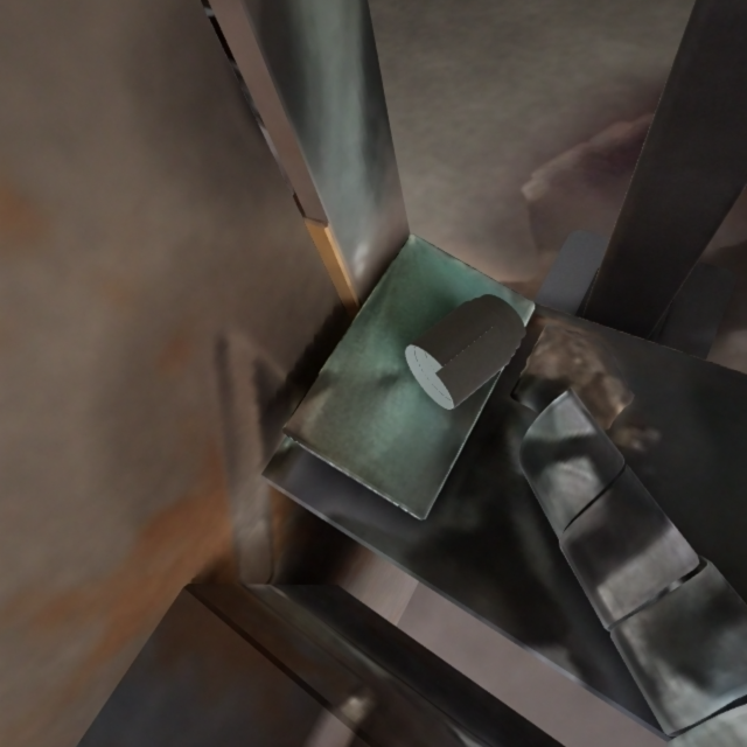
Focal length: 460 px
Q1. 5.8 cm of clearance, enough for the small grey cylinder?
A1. Yes

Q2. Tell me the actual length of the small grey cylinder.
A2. Around 5.3 cm

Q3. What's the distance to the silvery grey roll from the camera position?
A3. Around 15.7 cm

